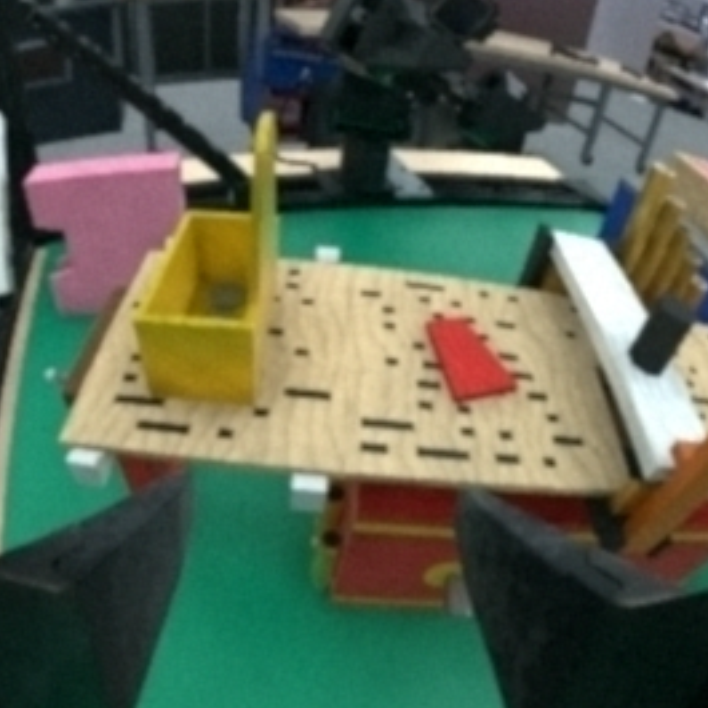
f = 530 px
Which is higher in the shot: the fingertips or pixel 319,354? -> Pixel 319,354.
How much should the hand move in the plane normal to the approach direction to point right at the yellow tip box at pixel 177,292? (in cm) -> 5.0cm left / 3.4cm up.
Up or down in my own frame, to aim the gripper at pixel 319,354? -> Up.
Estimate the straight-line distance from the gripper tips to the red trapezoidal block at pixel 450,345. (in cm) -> 10.6cm.
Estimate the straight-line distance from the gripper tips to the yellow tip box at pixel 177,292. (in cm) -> 10.8cm.
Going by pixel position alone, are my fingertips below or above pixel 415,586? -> Above.
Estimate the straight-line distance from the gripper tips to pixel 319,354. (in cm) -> 9.0cm.
